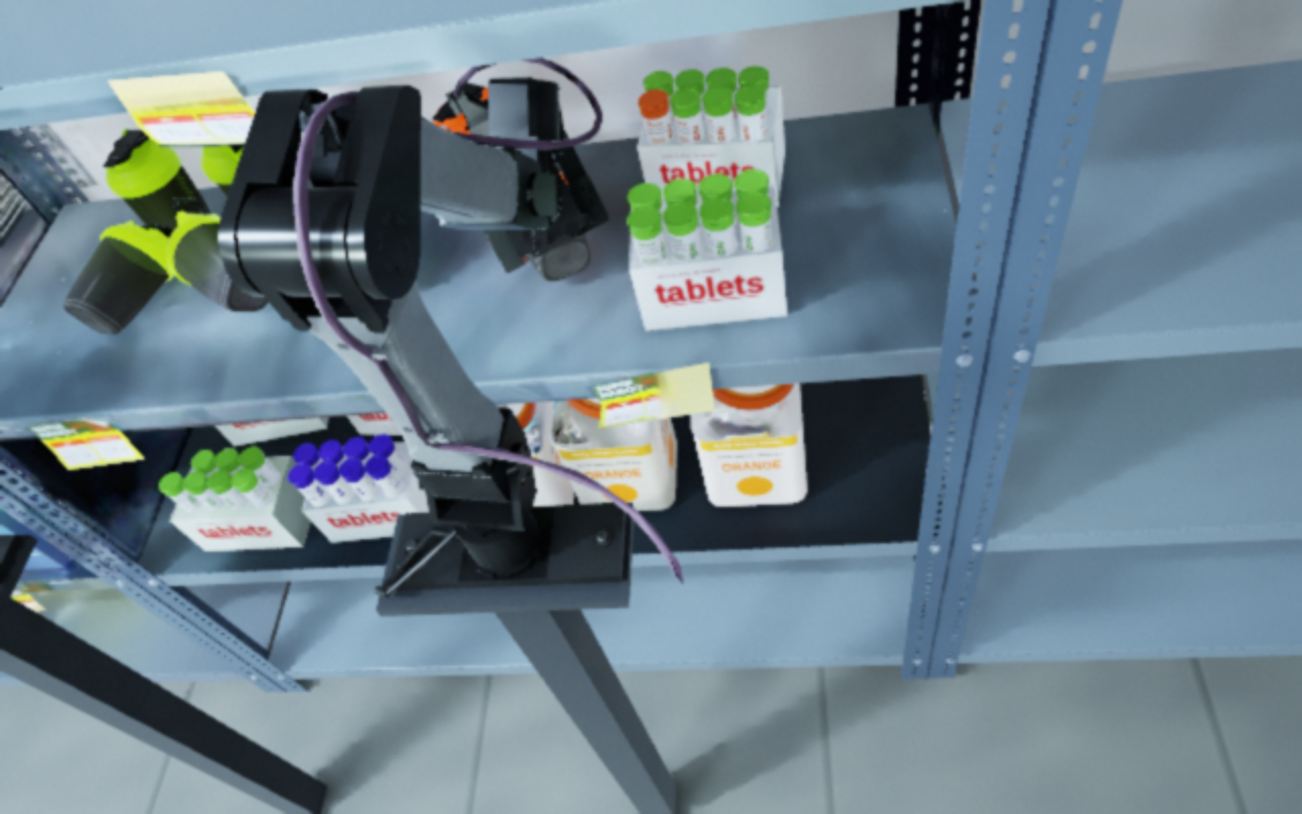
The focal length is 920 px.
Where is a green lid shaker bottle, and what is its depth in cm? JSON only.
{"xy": [106, 277], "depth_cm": 105.8}
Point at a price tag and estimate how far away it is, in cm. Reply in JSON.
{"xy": [196, 119], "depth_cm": 69.3}
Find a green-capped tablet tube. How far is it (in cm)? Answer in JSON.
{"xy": [680, 228], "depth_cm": 85.3}
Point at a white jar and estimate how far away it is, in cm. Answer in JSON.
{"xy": [741, 460], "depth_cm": 116.3}
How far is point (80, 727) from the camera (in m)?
1.776
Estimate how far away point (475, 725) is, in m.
1.645
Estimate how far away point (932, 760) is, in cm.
148.2
